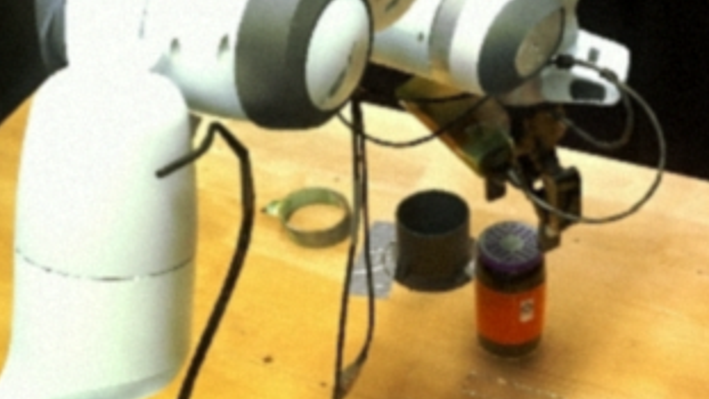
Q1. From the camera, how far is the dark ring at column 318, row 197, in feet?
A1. 5.8

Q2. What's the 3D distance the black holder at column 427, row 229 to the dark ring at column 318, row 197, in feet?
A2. 0.5

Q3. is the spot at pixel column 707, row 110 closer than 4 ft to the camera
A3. no

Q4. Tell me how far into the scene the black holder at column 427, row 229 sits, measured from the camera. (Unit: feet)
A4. 5.6

